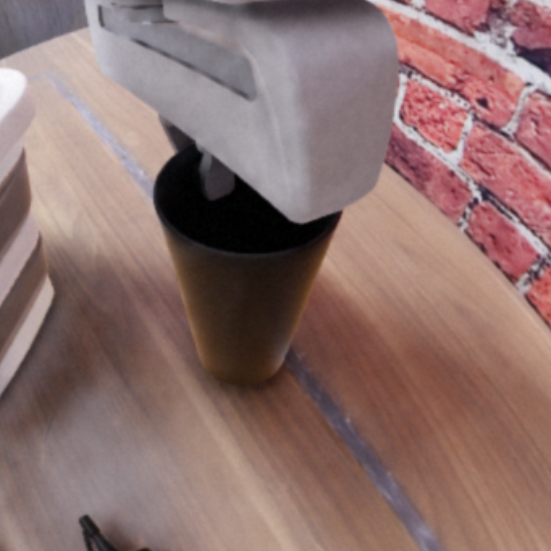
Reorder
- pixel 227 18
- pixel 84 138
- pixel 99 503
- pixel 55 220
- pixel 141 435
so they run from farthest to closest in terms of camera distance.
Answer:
pixel 84 138 > pixel 55 220 > pixel 141 435 > pixel 99 503 > pixel 227 18

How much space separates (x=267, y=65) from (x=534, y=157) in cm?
34.8

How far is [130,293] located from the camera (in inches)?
13.77

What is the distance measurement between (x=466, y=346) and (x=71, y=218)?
0.412 m

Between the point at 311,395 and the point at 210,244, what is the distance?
0.137 metres

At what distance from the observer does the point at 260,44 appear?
98 millimetres

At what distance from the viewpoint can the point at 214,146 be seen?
162 millimetres

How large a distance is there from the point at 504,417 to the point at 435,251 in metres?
0.182

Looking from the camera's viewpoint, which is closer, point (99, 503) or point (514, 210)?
point (99, 503)

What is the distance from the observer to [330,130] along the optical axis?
0.379ft

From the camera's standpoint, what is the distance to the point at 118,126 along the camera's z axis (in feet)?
1.678

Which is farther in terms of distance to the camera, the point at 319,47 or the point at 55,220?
the point at 55,220

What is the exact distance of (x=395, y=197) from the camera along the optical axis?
462 mm

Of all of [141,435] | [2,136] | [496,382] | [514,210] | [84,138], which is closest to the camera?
[2,136]

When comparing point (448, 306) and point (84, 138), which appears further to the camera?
point (84, 138)

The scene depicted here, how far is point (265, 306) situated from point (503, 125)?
32.0 centimetres

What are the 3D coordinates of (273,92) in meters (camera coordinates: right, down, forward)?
(0.001, -0.050, 0.107)

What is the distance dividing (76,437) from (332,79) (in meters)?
0.288

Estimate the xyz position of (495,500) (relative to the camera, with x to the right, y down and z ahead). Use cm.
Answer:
(18.7, 16.8, 26.9)

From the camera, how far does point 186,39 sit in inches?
5.56

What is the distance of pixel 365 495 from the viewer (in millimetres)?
266

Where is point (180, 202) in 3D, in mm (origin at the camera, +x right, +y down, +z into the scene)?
(-52, -41, 224)

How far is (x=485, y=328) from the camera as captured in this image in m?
0.367
